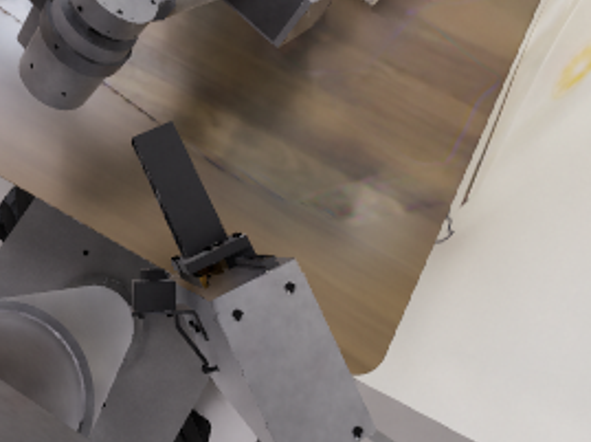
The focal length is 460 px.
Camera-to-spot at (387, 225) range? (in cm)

53.6

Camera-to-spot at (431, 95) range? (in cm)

57.1

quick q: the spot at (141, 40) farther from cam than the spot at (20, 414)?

Yes

